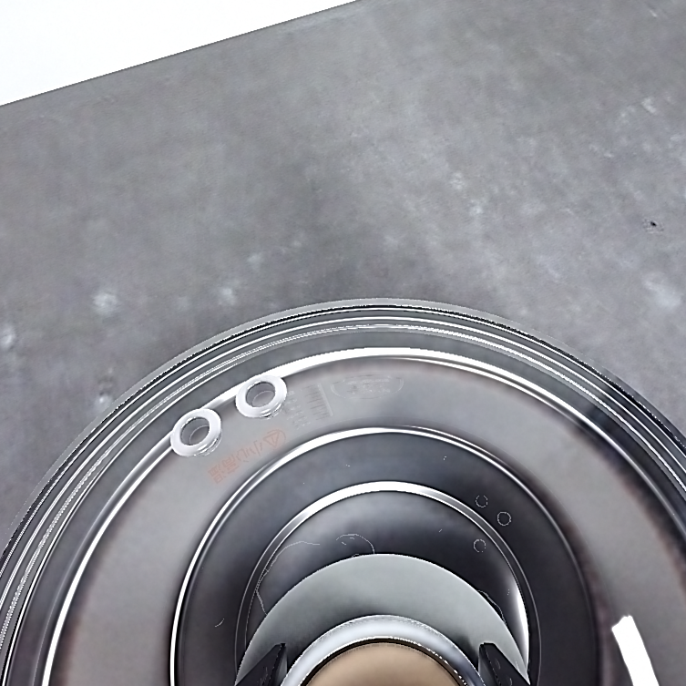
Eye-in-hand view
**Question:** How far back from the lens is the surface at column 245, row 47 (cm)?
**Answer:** 43.9 cm

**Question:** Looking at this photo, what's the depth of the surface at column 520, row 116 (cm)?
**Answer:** 39.0 cm

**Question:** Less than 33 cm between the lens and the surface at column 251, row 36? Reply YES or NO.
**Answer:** NO

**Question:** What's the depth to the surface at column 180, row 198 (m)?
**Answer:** 0.385 m

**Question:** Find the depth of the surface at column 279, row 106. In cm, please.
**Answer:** 41.2 cm

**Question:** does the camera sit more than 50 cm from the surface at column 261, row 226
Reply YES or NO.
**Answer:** NO

